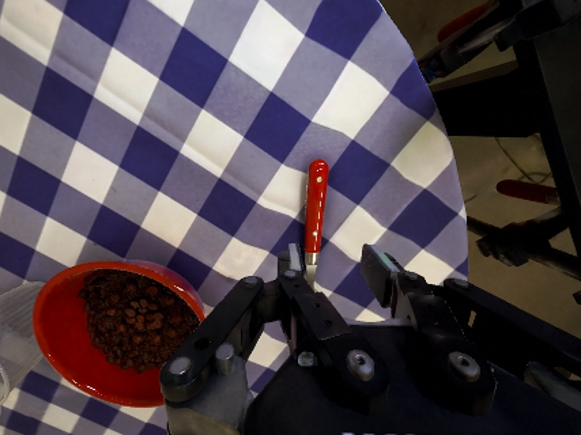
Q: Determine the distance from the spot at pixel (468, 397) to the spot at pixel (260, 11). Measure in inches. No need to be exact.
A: 10
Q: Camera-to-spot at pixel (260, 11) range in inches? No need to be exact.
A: 7
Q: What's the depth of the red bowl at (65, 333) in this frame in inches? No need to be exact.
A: 9
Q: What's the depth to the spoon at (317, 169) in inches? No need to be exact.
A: 9
